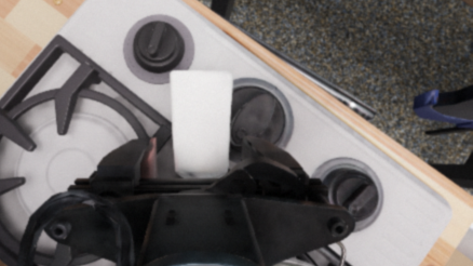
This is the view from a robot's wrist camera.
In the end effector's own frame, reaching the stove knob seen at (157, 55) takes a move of 0.026 meters left, 0.051 meters up and 0.052 meters forward.
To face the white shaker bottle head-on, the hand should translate 0.004 meters right and 0.019 meters up.
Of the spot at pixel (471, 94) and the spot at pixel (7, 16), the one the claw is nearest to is the spot at pixel (7, 16).
